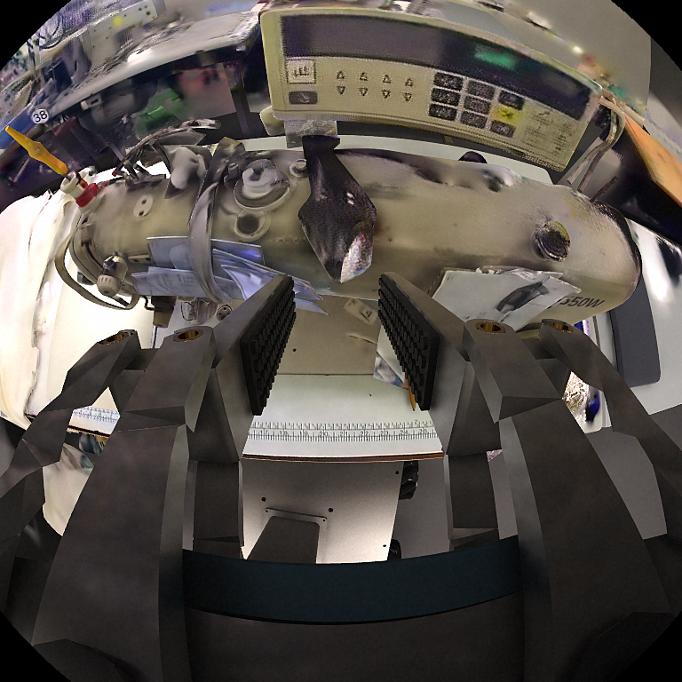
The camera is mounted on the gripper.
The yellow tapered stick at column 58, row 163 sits 112 millimeters from the camera.
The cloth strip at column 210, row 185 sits 158 millimeters from the camera.
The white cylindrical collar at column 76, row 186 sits 140 millimeters from the camera.
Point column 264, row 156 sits 168 millimeters from the camera.
